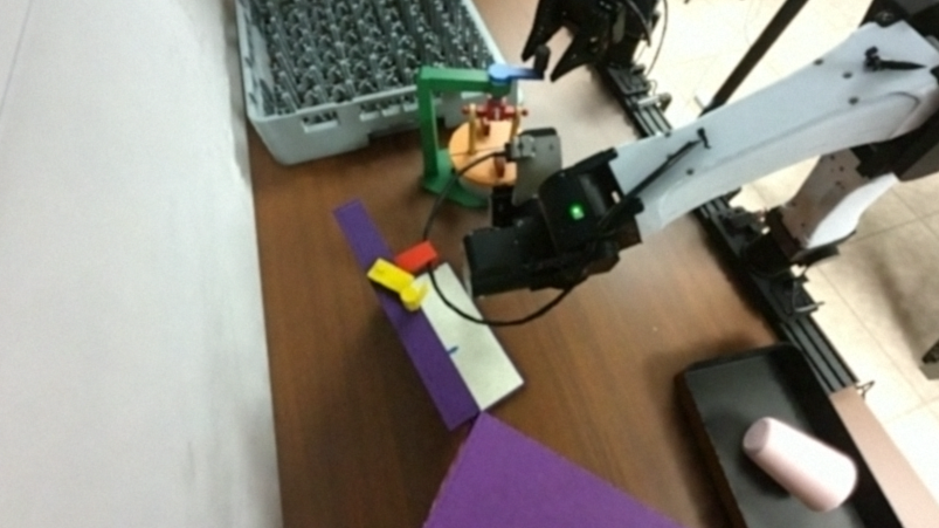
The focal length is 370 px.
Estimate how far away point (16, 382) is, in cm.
21.4
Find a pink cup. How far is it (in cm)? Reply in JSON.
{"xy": [796, 473], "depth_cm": 43.9}
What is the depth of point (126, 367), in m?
0.29
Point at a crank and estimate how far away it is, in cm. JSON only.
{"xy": [501, 74], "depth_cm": 48.4}
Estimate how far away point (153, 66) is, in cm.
45.3
